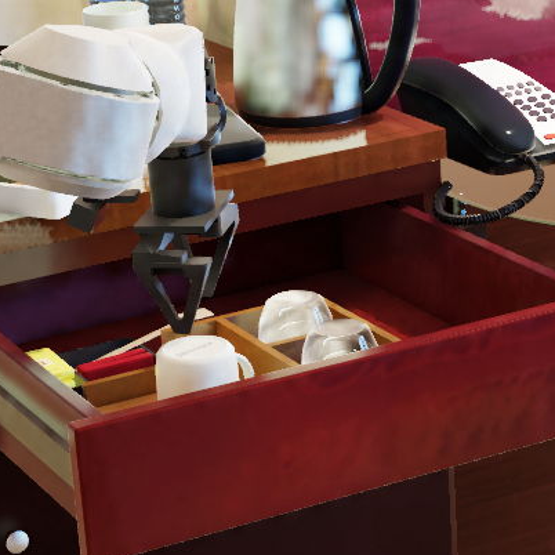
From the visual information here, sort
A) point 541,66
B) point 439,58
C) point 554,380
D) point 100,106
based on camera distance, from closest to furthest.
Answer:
point 100,106 < point 554,380 < point 439,58 < point 541,66

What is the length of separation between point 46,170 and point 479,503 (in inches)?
59.51

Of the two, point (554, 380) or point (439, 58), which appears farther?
point (439, 58)

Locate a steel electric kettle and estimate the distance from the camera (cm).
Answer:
[305, 3], 239.4 cm

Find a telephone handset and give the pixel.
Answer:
(517, 129)

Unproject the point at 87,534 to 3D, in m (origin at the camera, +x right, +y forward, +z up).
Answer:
(-0.159, 1.896, -0.215)

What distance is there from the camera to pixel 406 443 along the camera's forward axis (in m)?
2.022

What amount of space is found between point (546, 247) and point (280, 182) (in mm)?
645

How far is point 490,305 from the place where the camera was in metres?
2.268

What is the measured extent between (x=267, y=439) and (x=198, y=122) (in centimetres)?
29.1

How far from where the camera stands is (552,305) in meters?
2.072

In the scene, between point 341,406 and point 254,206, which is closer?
point 341,406

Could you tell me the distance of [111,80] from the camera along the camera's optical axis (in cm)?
151.0

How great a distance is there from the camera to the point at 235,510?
6.418ft

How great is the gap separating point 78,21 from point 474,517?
2.648 ft

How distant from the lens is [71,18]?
282.0cm

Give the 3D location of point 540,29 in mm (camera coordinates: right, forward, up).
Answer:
(320, 2777, 301)

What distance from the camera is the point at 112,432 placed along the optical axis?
1881 mm

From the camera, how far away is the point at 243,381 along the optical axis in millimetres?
1943
